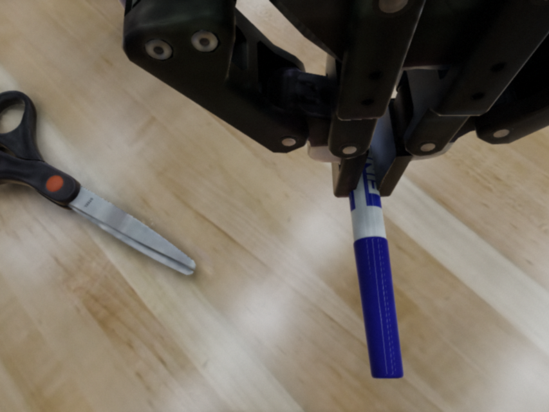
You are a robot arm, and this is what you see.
Query: Does the scissors @ <132, 230> lie farther from the camera than the marker @ <364, 198>? Answer in JSON.
Result: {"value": true}
Query: In the actual world, point <458, 315> is how far from the marker @ <364, 198>? (in cm) Answer in JSON.
Result: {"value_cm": 10.7}
Query: camera to point <458, 315> distance pls
(in cm) Answer in JSON.
Result: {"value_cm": 22.0}
Query: Depth to point <115, 196>, please. (in cm) Answer in JSON.
Result: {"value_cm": 25.2}
Query: Is point <2, 114> at less than 50 cm from the camera? Answer in JSON.
Result: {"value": true}
